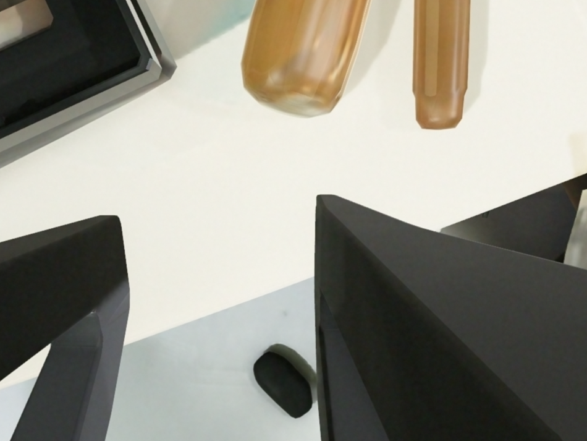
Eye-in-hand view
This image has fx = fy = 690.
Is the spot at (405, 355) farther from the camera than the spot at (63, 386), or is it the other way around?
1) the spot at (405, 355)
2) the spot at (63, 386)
2

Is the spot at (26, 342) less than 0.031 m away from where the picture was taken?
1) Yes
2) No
2

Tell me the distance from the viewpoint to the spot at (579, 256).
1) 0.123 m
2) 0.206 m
2

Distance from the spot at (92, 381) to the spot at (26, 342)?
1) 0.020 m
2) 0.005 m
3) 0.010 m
1

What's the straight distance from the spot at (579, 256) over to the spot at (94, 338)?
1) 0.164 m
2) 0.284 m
1

